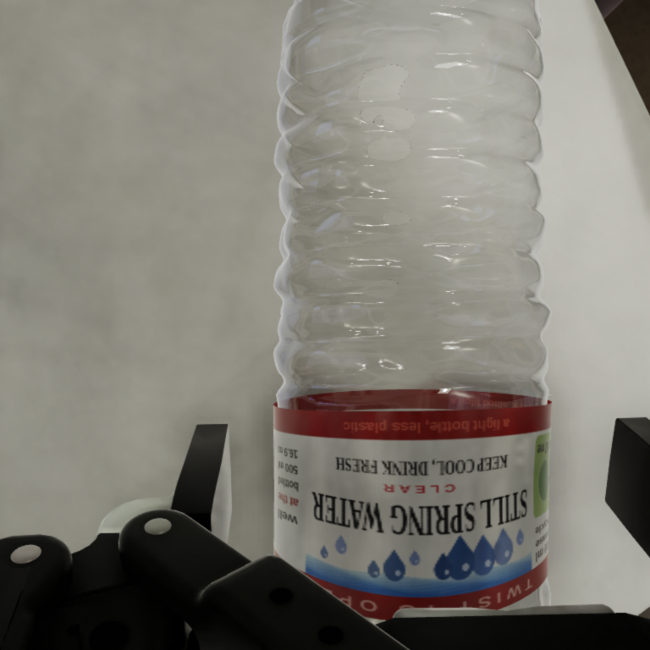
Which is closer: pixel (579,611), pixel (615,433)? pixel (579,611)
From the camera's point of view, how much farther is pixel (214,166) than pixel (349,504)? around 5.6 centimeters
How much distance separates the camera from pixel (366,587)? around 13.9 centimeters
